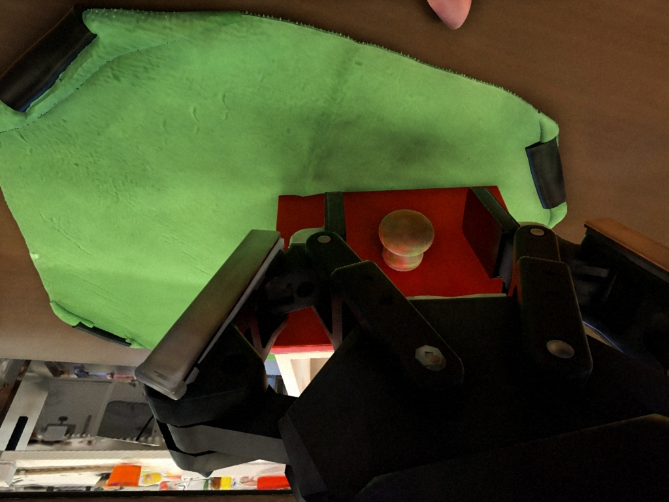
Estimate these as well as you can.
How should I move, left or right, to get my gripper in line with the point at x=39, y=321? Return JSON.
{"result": "left"}

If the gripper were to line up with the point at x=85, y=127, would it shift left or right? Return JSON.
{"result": "left"}

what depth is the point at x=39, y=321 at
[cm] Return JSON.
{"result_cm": 30.8}

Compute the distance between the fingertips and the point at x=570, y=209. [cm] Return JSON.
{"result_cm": 12.5}

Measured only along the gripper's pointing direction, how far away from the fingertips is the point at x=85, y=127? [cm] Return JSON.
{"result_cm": 2.1}

